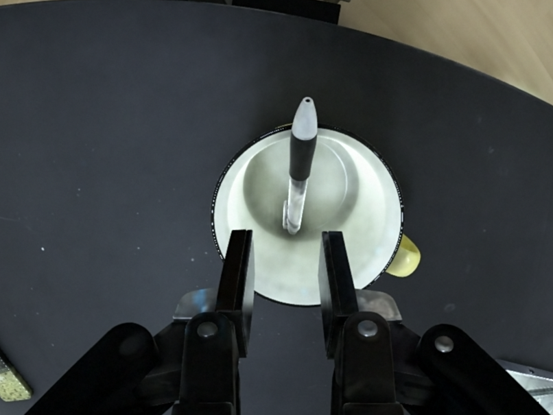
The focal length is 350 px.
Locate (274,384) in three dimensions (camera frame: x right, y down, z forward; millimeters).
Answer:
(-2, 168, 307)

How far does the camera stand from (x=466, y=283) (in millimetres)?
273

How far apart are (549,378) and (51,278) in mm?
550

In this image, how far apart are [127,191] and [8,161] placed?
0.123 meters

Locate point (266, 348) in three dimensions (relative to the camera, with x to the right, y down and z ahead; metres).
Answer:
(-0.009, 0.124, 0.293)

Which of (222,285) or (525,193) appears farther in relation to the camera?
(525,193)

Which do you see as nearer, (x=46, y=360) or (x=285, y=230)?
(x=285, y=230)

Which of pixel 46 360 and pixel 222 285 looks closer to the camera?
pixel 222 285

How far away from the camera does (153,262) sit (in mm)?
269

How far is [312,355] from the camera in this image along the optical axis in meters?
0.295

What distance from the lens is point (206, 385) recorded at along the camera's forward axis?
2.59 inches

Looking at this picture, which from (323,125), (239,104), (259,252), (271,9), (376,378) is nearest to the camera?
(376,378)

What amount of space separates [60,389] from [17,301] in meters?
0.318

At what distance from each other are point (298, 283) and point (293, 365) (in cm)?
14.6

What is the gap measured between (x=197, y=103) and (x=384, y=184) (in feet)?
0.456

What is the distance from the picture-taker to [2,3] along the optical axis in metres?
0.813

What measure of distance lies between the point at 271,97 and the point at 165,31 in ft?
0.293

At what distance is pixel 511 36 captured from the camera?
33.40 inches

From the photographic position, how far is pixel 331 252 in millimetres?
107

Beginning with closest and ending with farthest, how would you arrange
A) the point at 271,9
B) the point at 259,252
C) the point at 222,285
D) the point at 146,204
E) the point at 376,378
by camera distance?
the point at 376,378, the point at 222,285, the point at 259,252, the point at 146,204, the point at 271,9

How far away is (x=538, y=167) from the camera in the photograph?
0.792ft

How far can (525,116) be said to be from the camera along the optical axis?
0.753 feet

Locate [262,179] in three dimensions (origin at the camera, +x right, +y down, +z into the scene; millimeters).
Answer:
(-10, -19, 242)
